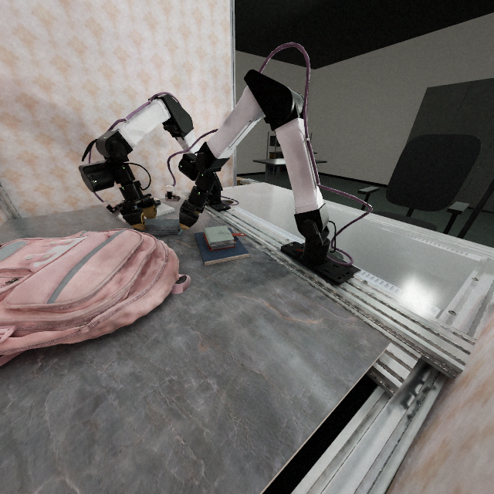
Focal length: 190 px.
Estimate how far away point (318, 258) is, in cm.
49.5
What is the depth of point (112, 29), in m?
0.76
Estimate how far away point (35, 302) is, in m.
0.29
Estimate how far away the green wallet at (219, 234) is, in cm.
57.0
